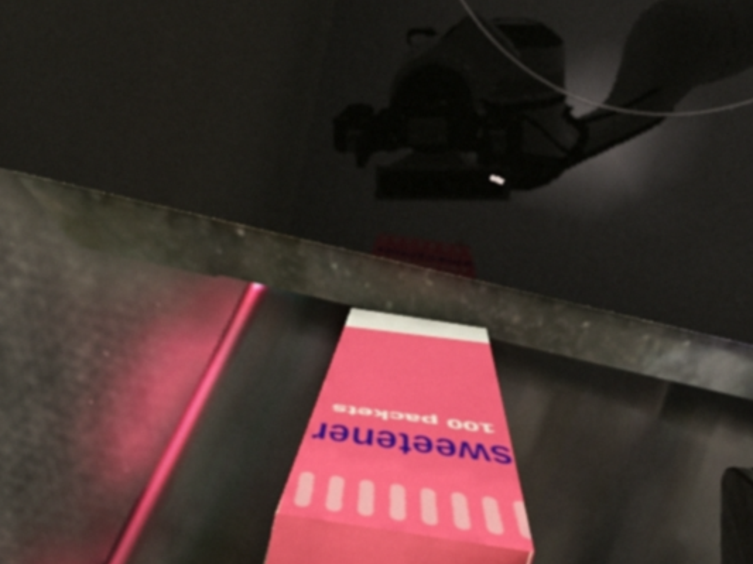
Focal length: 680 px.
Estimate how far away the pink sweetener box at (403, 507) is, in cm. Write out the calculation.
Actual span ≈ 6.1 cm
Edges: (288, 480), (531, 538)
Span in pixels = √((531 - 288)² + (538 - 480)²) = 250 px
Depth = focal length · actual span / span in pixels = 680 · 6.1 / 250 = 16.6 cm
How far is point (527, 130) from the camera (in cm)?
28.3
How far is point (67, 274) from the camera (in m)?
0.311
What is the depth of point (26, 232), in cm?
30.8
